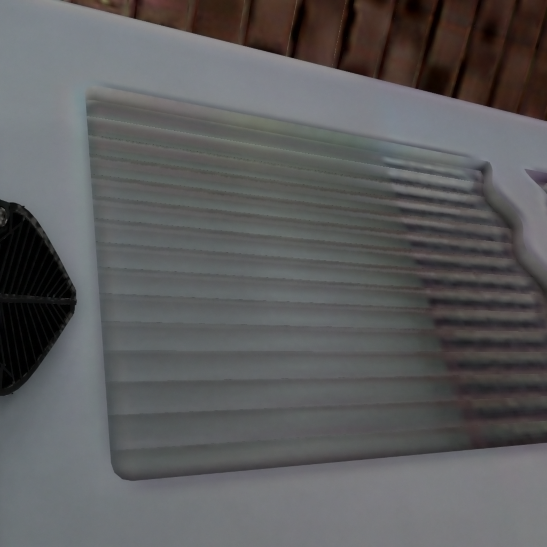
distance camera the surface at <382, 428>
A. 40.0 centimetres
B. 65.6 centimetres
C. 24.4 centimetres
C
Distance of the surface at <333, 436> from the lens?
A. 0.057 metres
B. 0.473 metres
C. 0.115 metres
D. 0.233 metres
D
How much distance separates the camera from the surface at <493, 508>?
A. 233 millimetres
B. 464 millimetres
A
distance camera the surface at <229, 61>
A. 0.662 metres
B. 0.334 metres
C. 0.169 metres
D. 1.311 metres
B
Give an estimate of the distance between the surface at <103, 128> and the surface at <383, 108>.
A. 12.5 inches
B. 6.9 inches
B
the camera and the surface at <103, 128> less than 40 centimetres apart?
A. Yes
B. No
A
